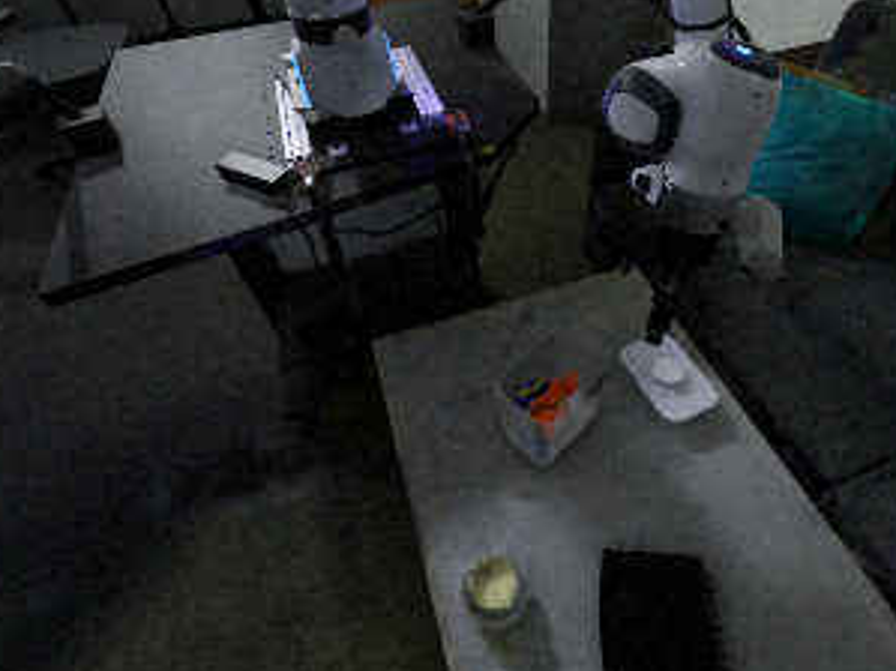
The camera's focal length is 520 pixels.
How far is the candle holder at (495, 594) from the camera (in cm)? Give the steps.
Physical span ≈ 7.8 cm
Opposite edges: (464, 591), (527, 591)
Span in the image = 527 - 464 = 63 px
Depth = focal length · physical span / span in the image = 520 · 7.8 / 63 = 64.4 cm
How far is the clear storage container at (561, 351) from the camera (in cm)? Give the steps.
Physical span ≈ 19.8 cm
Opposite edges: (506, 435), (597, 344)
Span in the image = √((597 - 506)² + (435 - 344)²) = 129 px
Depth = focal length · physical span / span in the image = 520 · 19.8 / 129 = 79.8 cm
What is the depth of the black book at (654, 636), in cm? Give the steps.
Physical span ≈ 14.1 cm
Opposite edges: (600, 636), (715, 636)
Span in the image = 715 - 600 = 115 px
Depth = focal length · physical span / span in the image = 520 · 14.1 / 115 = 63.8 cm
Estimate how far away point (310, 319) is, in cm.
119.2
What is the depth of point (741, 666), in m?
0.632
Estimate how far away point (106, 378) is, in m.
1.479
